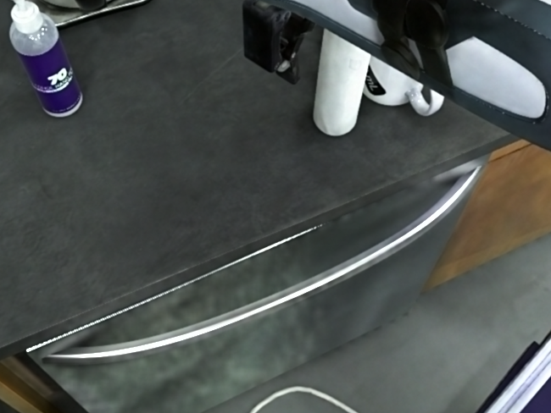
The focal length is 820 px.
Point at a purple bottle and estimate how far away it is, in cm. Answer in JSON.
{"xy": [52, 85], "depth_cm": 89.9}
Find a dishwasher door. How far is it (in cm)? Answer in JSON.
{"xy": [275, 290], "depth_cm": 107.7}
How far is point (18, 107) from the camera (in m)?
0.965
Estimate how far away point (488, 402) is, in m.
0.904
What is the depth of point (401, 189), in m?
0.972
